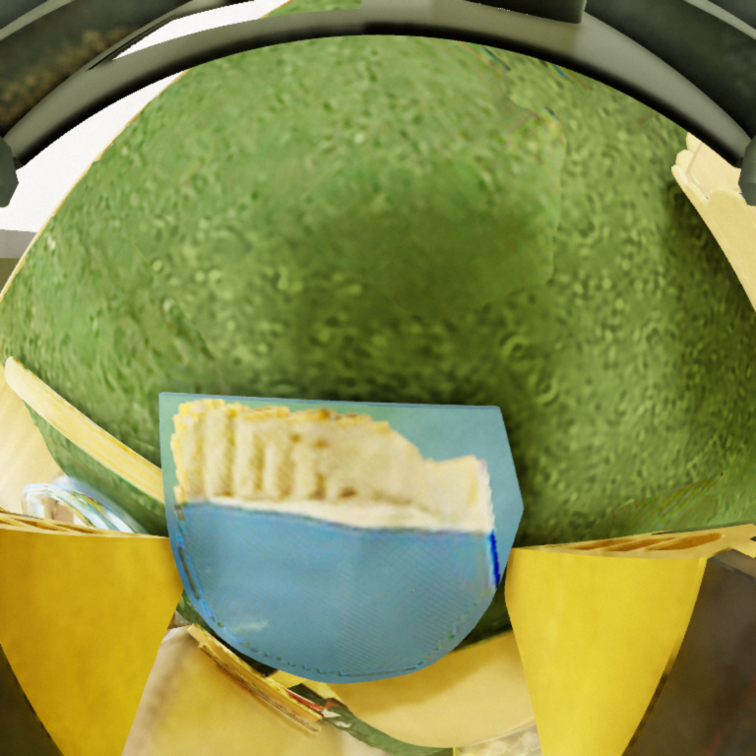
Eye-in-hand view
right shift needed to reach the short stick at (284, 697)? Write 1 for yes and 0 for no.
Answer:
0
How far does the hand need to go straight ahead to be even with the short stick at (284, 697)?
Answer:
0.7 centimeters along the approach axis.
For the short stick at (284, 697), give the up-or-down offset from the gripper's boresight in the wrist image.
Answer:
5.3 centimeters down.
